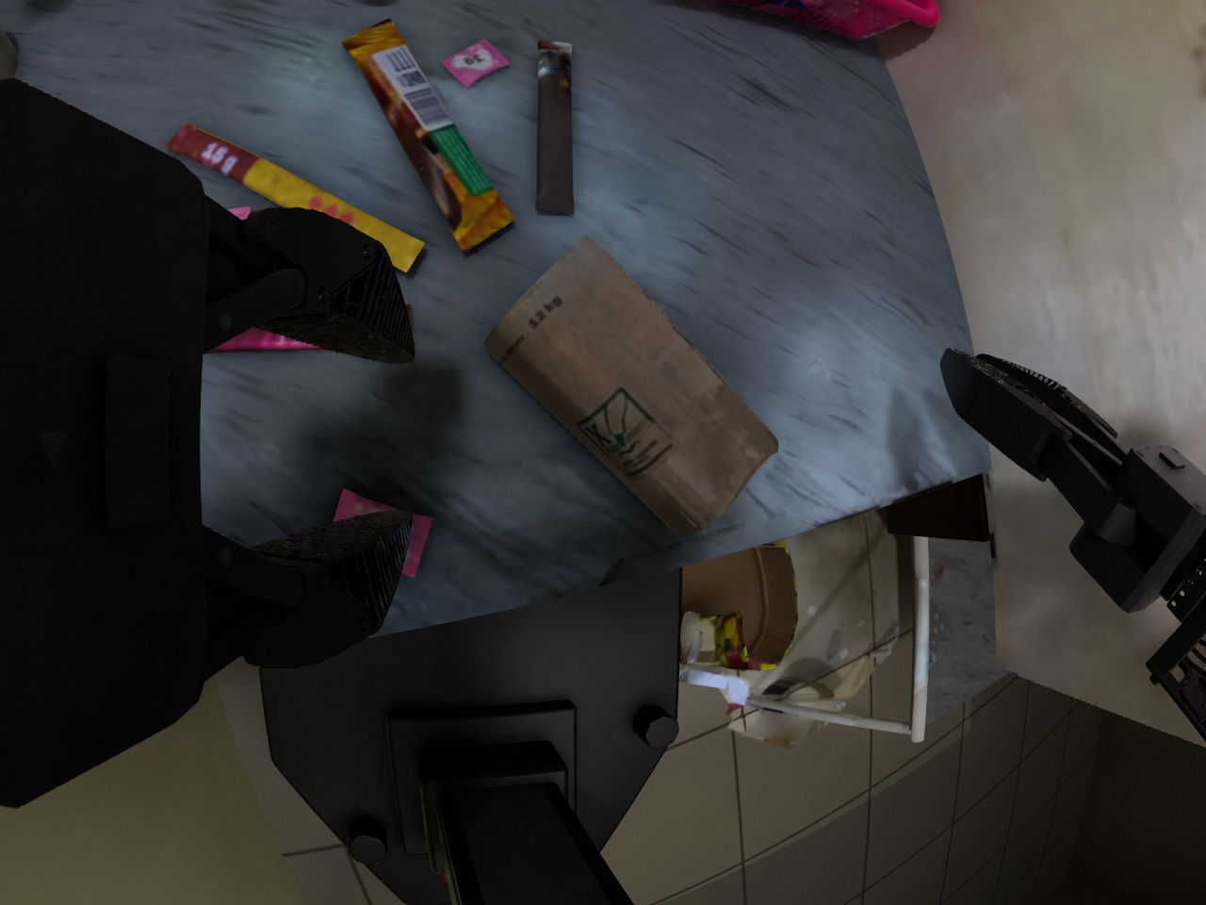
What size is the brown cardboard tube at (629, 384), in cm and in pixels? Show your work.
Actual size ≈ 13.8 cm
Endpoints: (531, 286), (739, 494)
Size in pixels = √((739 − 531)² + (494 − 286)²) = 294 px
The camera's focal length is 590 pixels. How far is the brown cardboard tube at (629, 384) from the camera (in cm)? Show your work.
Depth = focal length × actual size / size in pixels = 590 × 13.8 / 294 = 27.7 cm
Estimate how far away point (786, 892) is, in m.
1.214
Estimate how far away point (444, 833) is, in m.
0.520
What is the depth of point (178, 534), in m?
0.067
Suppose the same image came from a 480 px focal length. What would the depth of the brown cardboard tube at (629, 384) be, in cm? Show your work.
Depth = focal length × actual size / size in pixels = 480 × 13.8 / 294 = 22.5 cm
